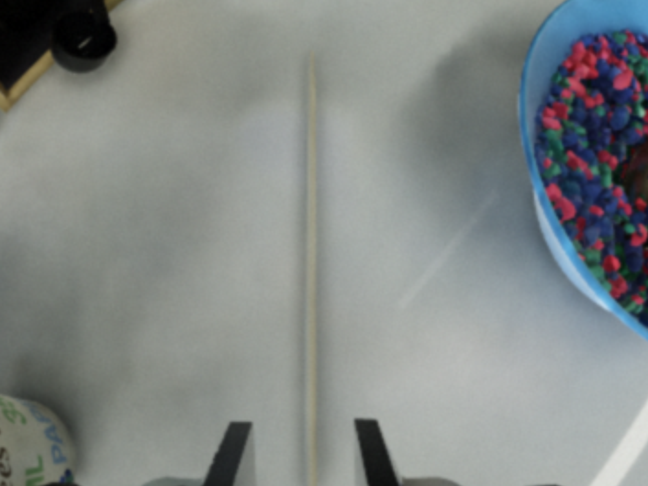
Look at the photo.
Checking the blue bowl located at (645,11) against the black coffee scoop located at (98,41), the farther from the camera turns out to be the black coffee scoop.
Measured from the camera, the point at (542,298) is 20 cm away.
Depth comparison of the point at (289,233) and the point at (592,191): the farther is the point at (289,233).
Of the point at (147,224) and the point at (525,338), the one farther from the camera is the point at (147,224).
